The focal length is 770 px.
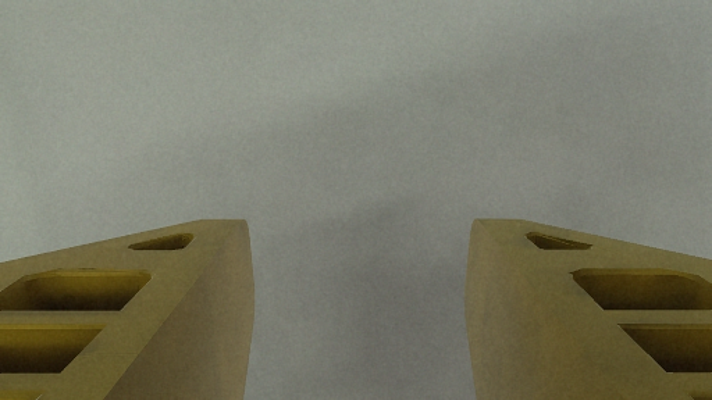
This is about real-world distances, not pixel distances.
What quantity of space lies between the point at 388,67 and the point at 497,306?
11.6 centimetres

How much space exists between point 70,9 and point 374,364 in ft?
0.376

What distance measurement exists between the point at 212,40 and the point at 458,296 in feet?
0.283

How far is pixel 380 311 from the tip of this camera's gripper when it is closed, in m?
0.099

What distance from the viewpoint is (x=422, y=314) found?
189mm

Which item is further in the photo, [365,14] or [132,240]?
[365,14]

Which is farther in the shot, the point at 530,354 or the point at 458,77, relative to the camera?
the point at 458,77

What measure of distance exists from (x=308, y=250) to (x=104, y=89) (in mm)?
63

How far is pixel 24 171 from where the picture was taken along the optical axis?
191 mm

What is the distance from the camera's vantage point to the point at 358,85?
185 mm

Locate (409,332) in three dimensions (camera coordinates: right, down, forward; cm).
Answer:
(1.3, 3.3, 18.9)

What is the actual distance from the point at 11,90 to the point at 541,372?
0.168 m

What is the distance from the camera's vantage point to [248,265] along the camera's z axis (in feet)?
0.295

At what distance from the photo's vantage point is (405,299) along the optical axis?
189mm

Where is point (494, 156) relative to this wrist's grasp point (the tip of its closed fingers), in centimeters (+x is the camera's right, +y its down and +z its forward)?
(3.3, -1.8, 9.3)

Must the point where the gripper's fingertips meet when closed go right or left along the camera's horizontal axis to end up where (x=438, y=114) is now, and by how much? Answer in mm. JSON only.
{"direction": "right", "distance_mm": 19}

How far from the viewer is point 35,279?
6.7 centimetres

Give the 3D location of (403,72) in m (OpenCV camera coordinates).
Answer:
(0.011, -0.030, 0.185)

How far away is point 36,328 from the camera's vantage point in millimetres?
55

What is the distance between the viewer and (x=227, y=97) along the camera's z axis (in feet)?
0.614

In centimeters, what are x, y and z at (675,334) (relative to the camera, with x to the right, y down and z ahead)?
(2.3, 1.0, 5.6)

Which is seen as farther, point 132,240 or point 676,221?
point 676,221

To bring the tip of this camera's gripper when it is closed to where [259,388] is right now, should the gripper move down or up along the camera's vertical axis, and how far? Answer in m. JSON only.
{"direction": "down", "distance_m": 0.040}

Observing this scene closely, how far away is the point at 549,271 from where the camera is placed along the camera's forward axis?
0.067m

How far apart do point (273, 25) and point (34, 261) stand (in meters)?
0.125
